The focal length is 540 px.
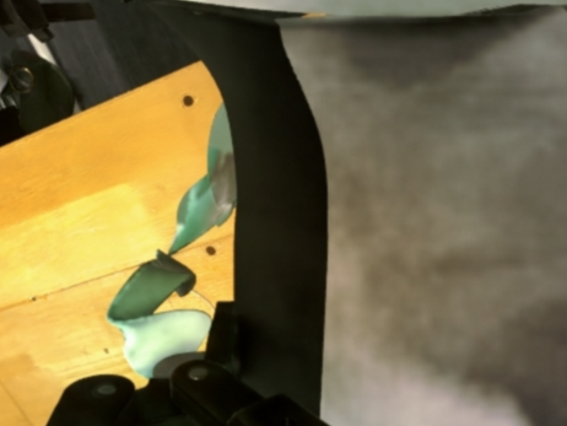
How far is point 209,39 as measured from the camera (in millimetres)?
154

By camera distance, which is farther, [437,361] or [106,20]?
[106,20]

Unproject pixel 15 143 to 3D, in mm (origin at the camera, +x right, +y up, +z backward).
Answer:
(-233, 61, -468)

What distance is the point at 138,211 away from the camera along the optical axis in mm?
475

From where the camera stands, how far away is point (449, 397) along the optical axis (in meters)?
0.124

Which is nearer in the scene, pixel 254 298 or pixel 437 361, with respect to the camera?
pixel 437 361

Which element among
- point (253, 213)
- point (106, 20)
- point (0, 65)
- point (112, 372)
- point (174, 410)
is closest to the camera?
point (174, 410)

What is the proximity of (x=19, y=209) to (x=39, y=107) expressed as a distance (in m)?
0.906

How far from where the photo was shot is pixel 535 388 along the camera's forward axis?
11.7 cm

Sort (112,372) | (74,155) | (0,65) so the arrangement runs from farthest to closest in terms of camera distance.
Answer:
(0,65) → (112,372) → (74,155)

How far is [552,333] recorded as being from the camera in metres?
0.112

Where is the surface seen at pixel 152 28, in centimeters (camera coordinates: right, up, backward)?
(-30.7, 43.2, -126.9)

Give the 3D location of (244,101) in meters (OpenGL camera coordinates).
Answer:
(-0.011, 0.030, -0.148)

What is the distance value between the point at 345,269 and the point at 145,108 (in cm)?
35.0

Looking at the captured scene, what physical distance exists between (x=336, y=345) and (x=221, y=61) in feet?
0.277

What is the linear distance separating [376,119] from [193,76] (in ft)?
1.056

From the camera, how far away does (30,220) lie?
1.628ft

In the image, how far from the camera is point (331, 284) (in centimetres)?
12.8

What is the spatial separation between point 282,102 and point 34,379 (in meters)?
0.551

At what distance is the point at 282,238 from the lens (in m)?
0.133

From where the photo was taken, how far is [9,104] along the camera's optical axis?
1361mm

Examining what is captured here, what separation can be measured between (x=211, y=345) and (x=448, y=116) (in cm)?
7.6

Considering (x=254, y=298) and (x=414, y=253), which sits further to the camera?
(x=254, y=298)
